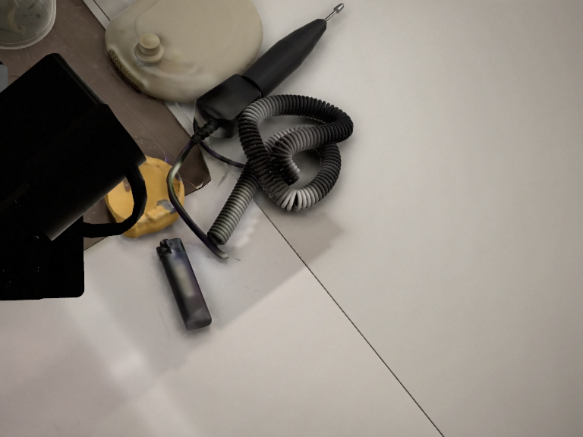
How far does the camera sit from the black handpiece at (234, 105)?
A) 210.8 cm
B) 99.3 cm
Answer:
B)
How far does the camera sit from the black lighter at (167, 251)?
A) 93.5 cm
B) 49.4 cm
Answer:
A)
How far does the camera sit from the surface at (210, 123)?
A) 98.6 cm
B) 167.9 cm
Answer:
A)
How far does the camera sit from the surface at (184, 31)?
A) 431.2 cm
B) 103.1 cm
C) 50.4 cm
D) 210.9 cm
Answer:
B)
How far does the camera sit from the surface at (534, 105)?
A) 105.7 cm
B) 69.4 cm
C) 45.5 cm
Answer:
A)
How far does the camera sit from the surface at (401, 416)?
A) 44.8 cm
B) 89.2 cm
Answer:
B)
